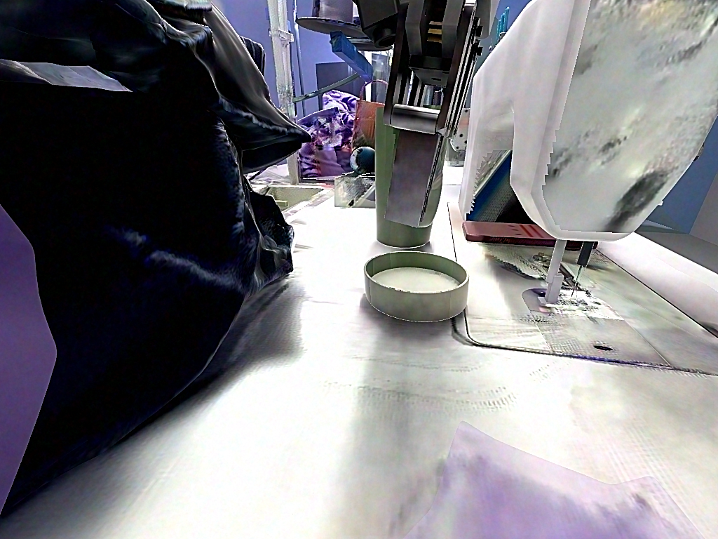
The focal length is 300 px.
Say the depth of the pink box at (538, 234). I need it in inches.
Around 16.6 inches.

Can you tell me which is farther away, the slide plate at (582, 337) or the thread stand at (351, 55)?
The thread stand.

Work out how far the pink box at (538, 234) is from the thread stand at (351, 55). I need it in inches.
Around 19.4 inches.

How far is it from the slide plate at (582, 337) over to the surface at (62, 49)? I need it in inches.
Around 13.4 inches.

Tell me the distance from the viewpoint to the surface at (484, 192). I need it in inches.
Around 19.6 inches.

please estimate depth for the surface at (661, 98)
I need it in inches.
Around 7.0 inches.

